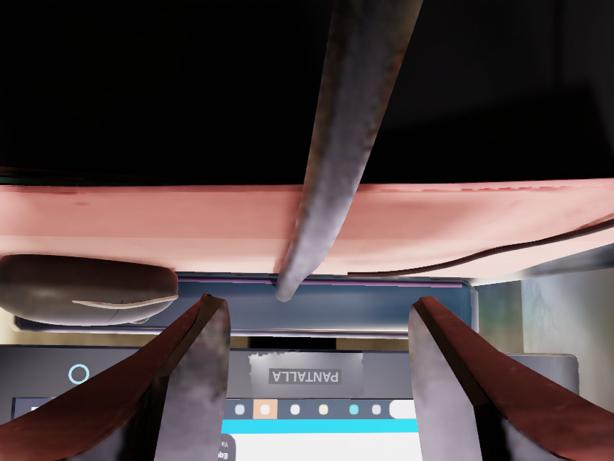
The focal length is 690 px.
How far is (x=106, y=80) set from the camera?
0.20 metres

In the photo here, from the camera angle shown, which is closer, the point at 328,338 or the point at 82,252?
the point at 82,252

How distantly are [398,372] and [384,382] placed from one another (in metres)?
0.01

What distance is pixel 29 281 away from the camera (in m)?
0.31

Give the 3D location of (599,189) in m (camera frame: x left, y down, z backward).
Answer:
(-0.074, -0.010, -0.175)

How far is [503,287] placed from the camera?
34.50 inches

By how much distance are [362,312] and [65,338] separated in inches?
16.26

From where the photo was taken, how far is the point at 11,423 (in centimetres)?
8.1

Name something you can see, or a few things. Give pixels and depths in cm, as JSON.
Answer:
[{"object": "dark grey mouse", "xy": [106, 297], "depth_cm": 32.7}, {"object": "long dark bar", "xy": [373, 52], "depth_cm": 9.3}]

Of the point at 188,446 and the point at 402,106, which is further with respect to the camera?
the point at 402,106

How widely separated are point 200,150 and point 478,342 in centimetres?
11.4

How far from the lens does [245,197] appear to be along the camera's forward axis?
7.30 inches

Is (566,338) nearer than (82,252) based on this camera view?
No

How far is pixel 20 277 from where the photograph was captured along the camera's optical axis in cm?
30.9

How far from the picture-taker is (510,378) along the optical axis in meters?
0.09

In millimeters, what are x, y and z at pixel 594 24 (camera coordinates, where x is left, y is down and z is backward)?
(-99, -71, -237)

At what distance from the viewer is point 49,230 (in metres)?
0.24

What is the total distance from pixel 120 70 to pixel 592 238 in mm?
164
